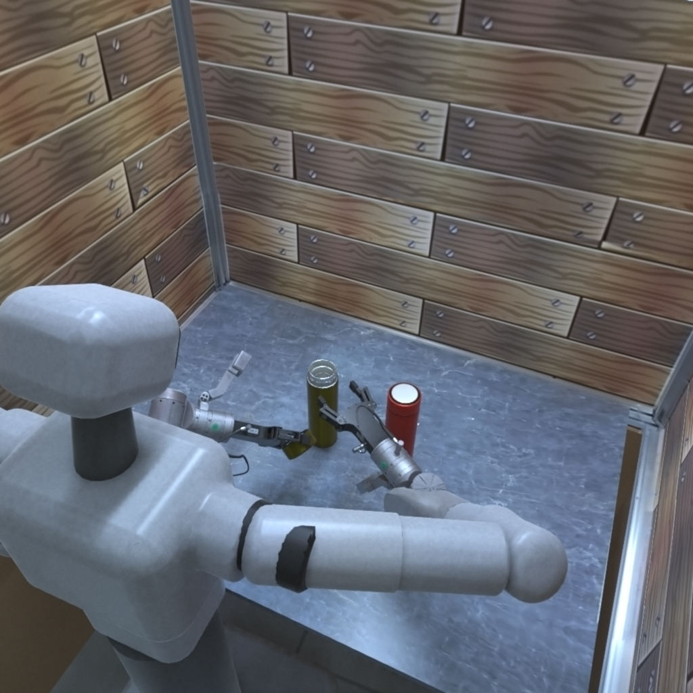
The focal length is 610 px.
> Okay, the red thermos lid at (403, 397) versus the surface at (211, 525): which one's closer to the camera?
The surface at (211, 525).
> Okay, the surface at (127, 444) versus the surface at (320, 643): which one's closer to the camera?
The surface at (127, 444).
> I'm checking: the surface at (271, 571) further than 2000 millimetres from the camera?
No.
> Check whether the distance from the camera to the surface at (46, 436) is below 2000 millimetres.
Yes.
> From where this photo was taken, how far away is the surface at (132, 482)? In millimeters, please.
698 millimetres.
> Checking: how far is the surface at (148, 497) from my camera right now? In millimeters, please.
684 millimetres.
